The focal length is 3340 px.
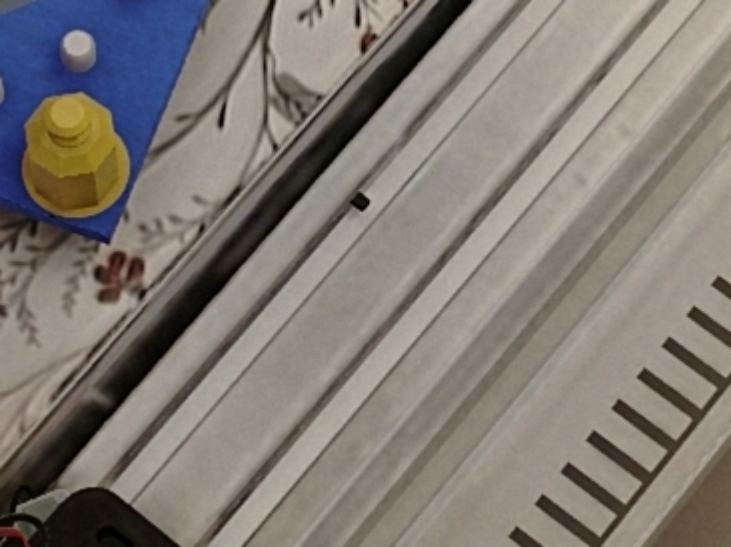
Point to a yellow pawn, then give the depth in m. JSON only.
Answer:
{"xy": [64, 142], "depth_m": 0.840}

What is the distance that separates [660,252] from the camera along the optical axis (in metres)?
0.90

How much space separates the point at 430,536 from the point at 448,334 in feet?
0.18

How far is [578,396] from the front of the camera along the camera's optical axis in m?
0.89

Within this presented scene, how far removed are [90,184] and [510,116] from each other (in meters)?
0.13

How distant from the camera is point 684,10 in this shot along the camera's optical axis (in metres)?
0.94

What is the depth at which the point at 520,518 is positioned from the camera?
2.870 feet

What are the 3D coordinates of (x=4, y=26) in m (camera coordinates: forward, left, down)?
(0.885, 0.096, -0.065)

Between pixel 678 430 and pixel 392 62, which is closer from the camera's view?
pixel 678 430

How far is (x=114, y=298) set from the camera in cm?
89.3

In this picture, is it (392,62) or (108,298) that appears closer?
(108,298)

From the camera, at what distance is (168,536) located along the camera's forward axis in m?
0.87

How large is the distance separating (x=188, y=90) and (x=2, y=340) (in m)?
0.09

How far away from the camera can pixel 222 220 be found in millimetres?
904

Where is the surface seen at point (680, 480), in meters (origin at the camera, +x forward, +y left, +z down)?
(0.881, -0.083, 0.054)

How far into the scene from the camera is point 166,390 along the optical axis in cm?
88.5

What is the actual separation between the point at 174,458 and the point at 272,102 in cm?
10.4

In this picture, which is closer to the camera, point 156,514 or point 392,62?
point 156,514
